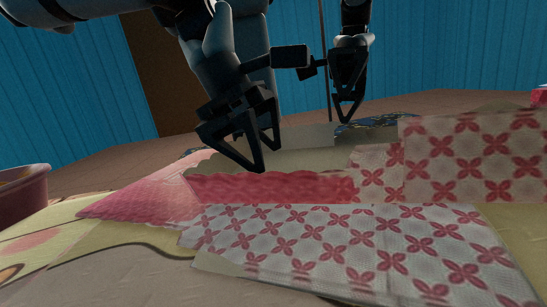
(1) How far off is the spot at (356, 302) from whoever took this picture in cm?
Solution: 13.0 cm
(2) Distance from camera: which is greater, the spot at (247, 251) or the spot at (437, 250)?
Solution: the spot at (247, 251)
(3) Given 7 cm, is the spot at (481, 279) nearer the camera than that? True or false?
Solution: false
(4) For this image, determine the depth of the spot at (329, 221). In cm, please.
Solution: 19.8 cm
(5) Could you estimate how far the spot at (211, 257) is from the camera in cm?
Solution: 18.6 cm
